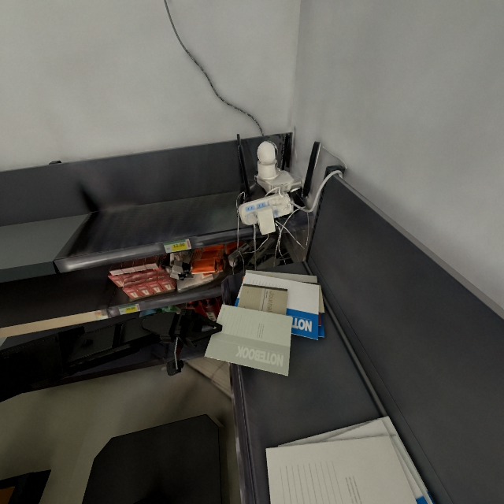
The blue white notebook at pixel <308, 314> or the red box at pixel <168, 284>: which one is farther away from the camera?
red box
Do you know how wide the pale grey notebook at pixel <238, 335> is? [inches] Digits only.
6.9
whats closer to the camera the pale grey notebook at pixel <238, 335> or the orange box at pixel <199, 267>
pale grey notebook
